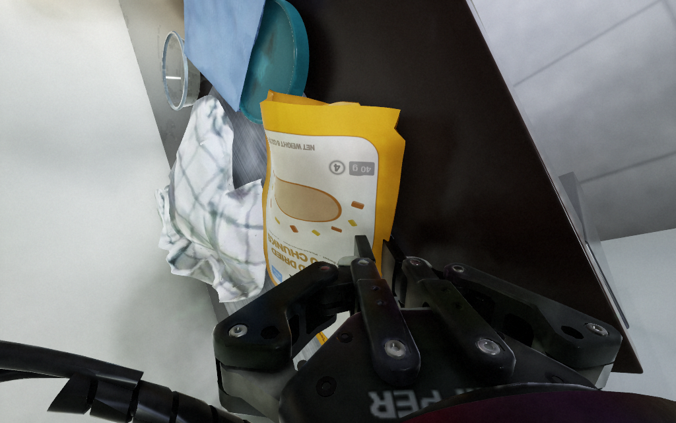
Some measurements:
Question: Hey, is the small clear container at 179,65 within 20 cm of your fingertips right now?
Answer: no

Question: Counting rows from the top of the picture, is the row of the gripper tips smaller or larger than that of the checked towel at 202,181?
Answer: larger

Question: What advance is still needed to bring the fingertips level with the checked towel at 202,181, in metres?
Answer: 0.129 m

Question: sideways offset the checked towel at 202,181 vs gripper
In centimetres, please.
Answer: left 16.1 cm

